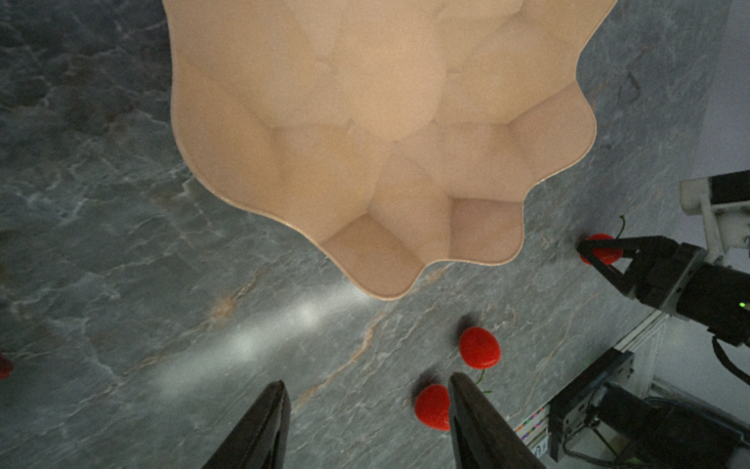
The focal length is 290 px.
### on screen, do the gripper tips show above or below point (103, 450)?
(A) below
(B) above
(B)

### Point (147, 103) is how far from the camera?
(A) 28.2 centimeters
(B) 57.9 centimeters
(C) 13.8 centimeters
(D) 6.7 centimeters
(C)

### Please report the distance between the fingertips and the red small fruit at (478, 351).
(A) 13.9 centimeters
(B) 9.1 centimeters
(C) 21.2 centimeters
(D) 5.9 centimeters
(C)

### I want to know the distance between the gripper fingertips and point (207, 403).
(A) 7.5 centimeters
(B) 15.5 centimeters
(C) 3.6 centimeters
(B)

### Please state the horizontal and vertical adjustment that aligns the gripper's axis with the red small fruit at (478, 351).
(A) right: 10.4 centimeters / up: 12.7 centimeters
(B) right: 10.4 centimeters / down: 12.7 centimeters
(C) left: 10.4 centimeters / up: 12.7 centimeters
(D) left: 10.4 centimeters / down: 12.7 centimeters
(B)

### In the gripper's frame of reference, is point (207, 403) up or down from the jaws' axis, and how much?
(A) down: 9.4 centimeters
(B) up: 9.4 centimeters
(A)

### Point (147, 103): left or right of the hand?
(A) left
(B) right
(A)

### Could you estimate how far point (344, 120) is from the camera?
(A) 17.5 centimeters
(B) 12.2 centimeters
(A)

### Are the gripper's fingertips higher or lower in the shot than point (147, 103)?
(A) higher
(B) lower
(B)

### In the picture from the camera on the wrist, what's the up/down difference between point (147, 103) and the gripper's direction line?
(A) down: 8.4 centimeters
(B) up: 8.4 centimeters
(B)

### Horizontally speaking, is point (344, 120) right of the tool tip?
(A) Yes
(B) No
(B)

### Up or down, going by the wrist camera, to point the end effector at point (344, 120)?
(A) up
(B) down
(A)

